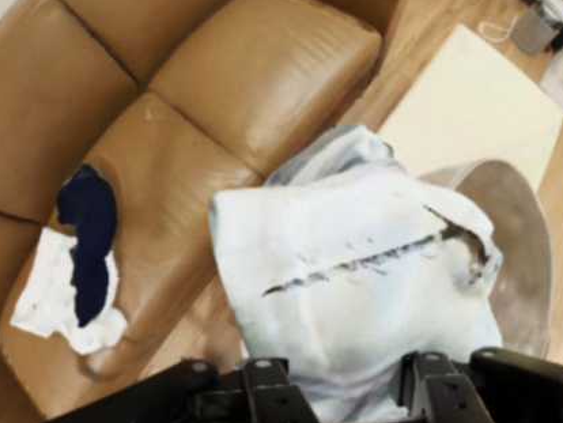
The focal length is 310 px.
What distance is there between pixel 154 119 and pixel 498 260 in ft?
2.965

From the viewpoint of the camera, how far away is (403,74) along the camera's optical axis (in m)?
1.261

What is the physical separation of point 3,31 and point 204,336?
4.013ft

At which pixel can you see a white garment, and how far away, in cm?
(55,269), 76.0 cm

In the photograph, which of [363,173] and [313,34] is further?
[313,34]

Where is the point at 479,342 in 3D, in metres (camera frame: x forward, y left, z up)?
(0.093, -0.073, -0.049)

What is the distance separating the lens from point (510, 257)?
18.38 inches

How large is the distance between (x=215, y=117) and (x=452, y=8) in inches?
58.85

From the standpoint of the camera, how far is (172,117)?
844 millimetres

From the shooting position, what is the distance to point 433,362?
0.080 m

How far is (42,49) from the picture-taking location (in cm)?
57.2

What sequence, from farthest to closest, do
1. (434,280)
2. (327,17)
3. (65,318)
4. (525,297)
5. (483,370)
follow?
(327,17) → (65,318) → (525,297) → (434,280) → (483,370)

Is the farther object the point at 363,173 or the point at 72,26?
the point at 72,26

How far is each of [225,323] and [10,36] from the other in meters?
1.187

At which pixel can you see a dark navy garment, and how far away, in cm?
[91, 197], 73.2 cm

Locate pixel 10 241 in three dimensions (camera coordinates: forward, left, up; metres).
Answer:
(0.758, 0.889, -0.096)

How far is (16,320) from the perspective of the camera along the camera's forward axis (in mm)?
719

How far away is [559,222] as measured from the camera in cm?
110.4

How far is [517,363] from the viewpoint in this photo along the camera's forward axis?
65mm
